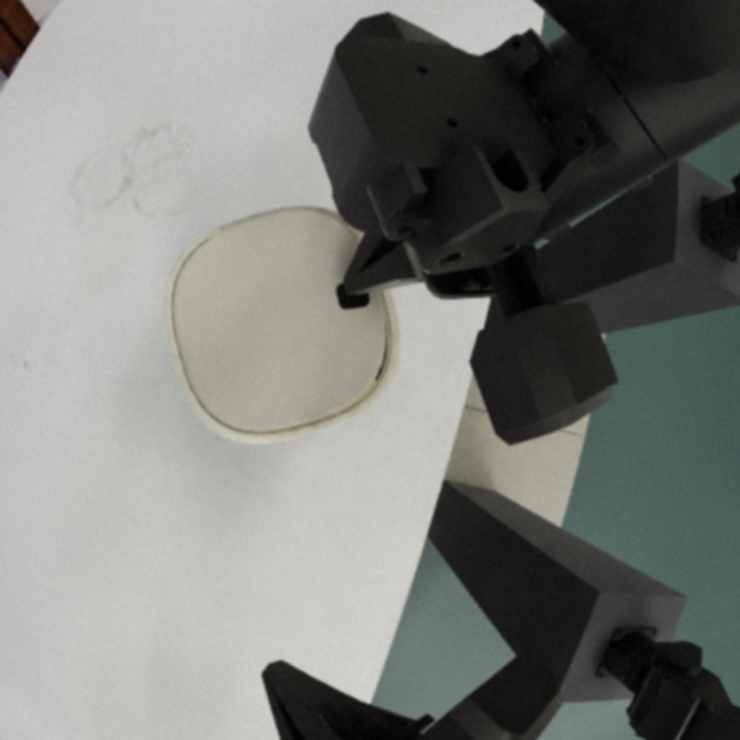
Where along the depth axis is the surface at (617, 345), counting from the camera? Answer: I'd say 48.3 inches.
I'd like the distance from the camera to the surface at (142, 294). Answer: Estimated at 14.9 inches.
distance camera the surface at (644, 152) Answer: It's roughly 4.5 inches from the lens.
Give me the range from the camera to the surface at (682, 319). Answer: It's about 49.4 inches away.
In this picture, how far from the camera is the surface at (718, 268)? Answer: It's roughly 17.3 inches from the lens.
Distance of the surface at (597, 300) from the lens? Answer: Approximately 25.2 inches.
